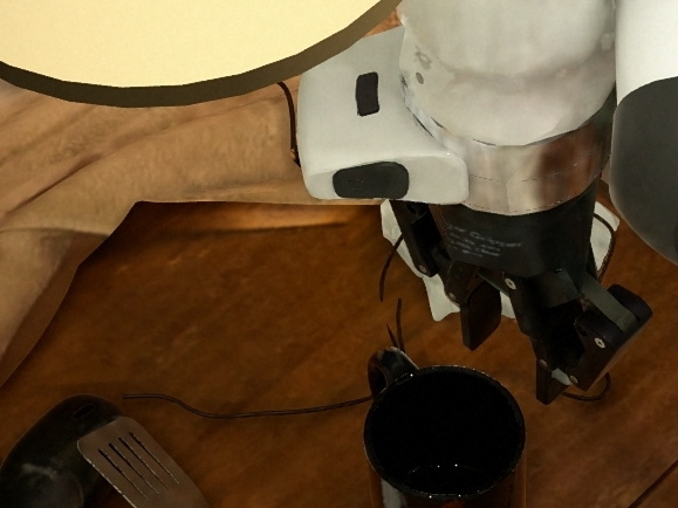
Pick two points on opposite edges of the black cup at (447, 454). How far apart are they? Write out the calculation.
True size ~ 8.1 cm
Edge pixels: (365, 454), (525, 454)
Apparent size = 525 - 365 = 160 px
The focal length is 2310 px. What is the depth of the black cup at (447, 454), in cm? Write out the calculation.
Depth = focal length * true size / apparent size = 2310 * 8.1 / 160 = 116.9 cm
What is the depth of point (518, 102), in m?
0.88
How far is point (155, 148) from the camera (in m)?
1.36
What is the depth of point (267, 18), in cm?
21.6
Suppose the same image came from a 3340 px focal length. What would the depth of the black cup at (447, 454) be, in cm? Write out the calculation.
Depth = focal length * true size / apparent size = 3340 * 8.1 / 160 = 169.1 cm
